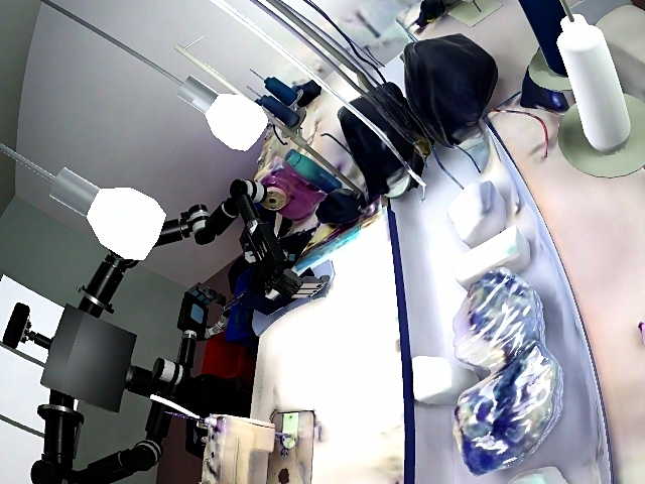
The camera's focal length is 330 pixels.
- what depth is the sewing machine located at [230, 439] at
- 24.1 inches
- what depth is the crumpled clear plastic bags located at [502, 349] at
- 22.5 inches
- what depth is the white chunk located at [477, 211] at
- 30.8 inches
